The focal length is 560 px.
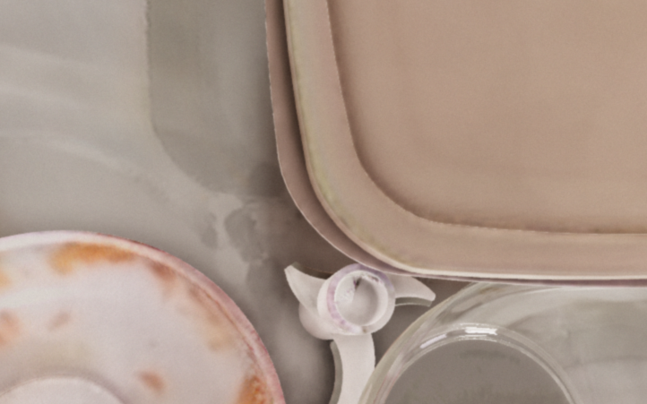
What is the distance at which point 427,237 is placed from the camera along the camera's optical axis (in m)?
0.12

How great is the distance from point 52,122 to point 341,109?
125 mm

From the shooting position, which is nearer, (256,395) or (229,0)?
(256,395)

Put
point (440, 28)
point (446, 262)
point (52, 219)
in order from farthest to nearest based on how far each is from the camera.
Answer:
point (52, 219) → point (440, 28) → point (446, 262)

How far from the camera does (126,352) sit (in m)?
0.15

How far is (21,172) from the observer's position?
19.1cm

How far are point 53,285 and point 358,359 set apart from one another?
0.09m

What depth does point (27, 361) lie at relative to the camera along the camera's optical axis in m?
0.15

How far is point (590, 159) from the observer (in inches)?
5.21

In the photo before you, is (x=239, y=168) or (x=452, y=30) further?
(x=239, y=168)

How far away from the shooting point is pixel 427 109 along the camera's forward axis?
0.425ft

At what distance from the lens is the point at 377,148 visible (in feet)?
0.41

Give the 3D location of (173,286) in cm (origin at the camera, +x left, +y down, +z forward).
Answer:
(4.2, 2.4, 15.7)

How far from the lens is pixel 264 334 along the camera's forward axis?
7.45 inches

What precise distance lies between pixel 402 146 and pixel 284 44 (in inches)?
1.41

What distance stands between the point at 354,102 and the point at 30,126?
0.13 meters

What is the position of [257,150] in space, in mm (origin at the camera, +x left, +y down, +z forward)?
(24, -19, 204)

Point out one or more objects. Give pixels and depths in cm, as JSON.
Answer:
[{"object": "container", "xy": [288, 116], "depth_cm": 12.4}]
